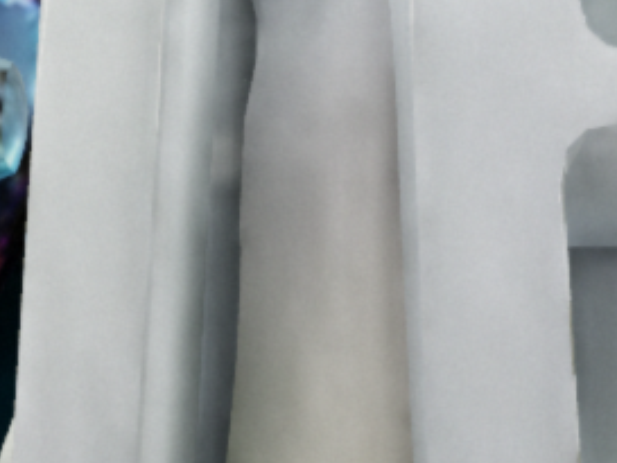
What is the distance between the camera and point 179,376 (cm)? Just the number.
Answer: 11.0
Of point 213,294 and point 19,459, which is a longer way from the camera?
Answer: point 213,294
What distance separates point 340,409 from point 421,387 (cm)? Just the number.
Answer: 1.0
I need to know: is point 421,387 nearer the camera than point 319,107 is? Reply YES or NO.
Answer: YES
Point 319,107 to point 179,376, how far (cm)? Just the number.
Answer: 3.2
